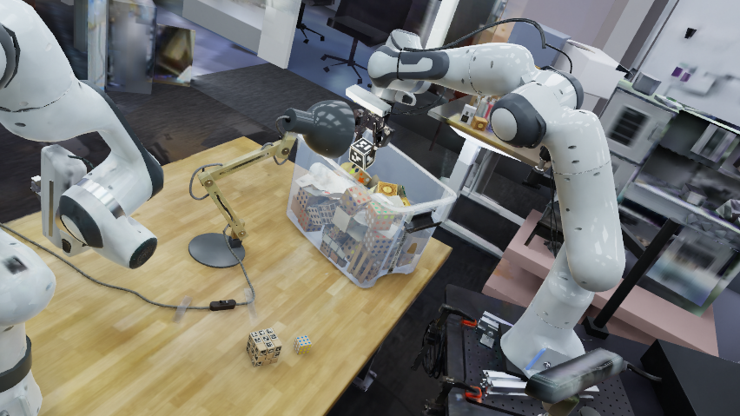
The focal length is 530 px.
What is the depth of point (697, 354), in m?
1.50
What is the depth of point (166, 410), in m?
1.02
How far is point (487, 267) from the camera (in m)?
3.23
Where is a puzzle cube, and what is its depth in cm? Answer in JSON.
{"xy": [269, 348], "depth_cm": 114.5}
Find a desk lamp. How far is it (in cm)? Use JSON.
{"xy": [315, 125], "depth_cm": 131.0}
